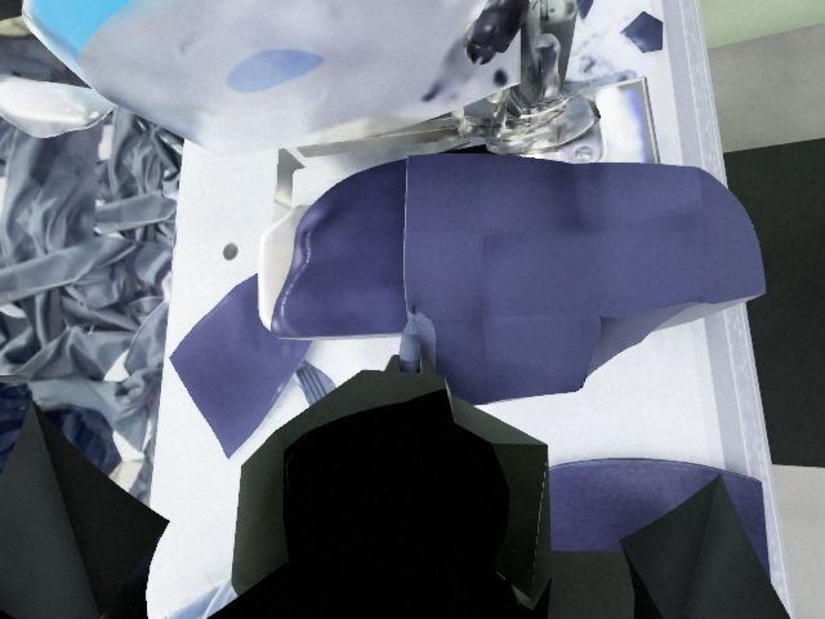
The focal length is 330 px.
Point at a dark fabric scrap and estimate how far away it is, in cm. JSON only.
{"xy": [649, 31], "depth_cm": 26.0}
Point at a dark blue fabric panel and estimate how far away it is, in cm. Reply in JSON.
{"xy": [570, 243], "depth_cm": 14.4}
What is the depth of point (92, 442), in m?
1.282
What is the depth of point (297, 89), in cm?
9.9
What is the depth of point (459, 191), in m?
0.149
